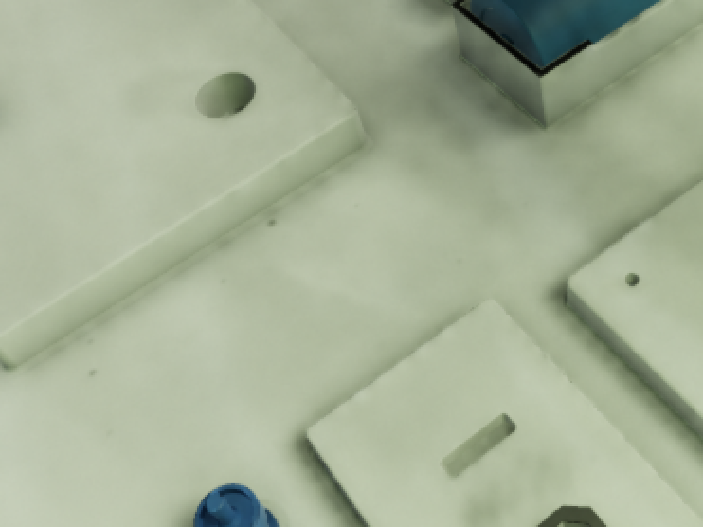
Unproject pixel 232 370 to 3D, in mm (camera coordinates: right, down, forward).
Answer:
(-27, 25, 243)

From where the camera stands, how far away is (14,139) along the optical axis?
28.5 cm

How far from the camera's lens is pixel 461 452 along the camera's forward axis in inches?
8.35

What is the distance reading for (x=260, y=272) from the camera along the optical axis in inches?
10.13

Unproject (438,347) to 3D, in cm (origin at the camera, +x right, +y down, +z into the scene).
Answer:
(2.0, 1.8, 22.3)

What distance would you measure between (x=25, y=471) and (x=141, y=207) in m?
0.066

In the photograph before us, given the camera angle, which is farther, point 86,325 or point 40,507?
point 86,325

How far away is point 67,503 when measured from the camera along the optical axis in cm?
23.4

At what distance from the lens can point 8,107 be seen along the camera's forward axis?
0.961 ft

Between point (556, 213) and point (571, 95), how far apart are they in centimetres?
3.5

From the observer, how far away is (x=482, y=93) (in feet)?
0.900

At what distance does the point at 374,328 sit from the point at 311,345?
1.5cm

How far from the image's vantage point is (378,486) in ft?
0.686

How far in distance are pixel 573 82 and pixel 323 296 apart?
85 mm

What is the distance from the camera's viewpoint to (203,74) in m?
0.283

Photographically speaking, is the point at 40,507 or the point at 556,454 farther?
the point at 40,507

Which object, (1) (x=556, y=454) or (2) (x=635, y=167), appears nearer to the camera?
(1) (x=556, y=454)
